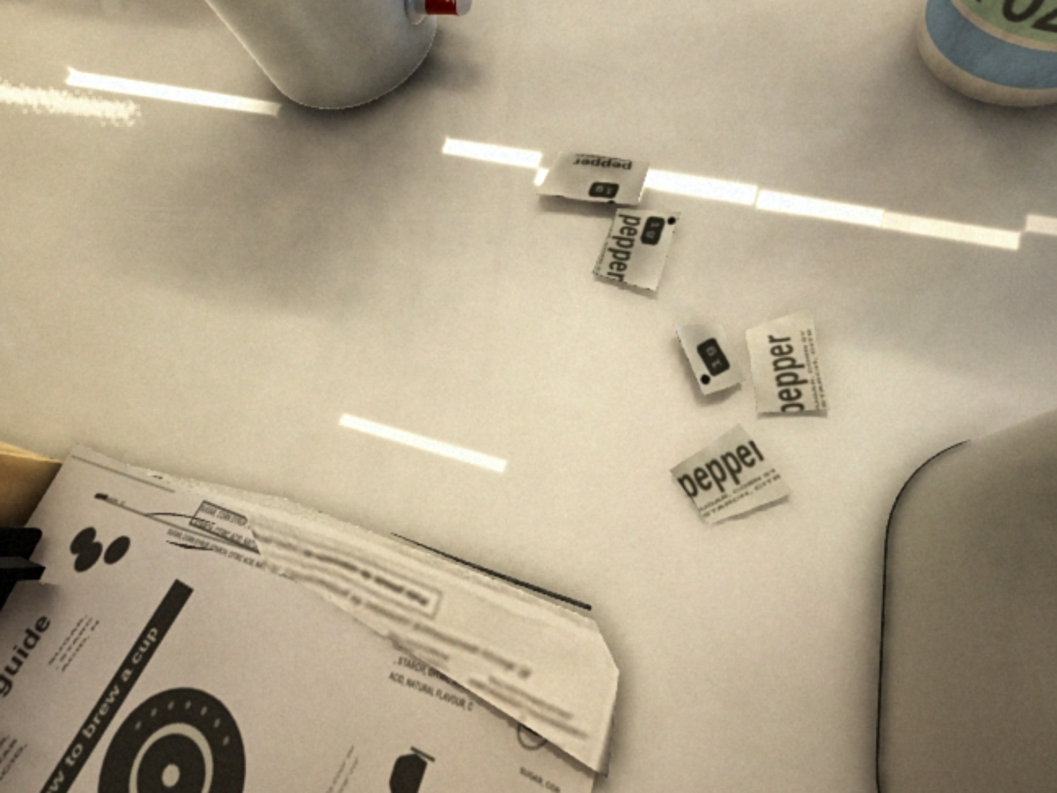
The real width of the small packet @ (626, 261) is roughly 22 mm.
The estimated depth of the small packet @ (626, 261) from the camera is 189 mm.
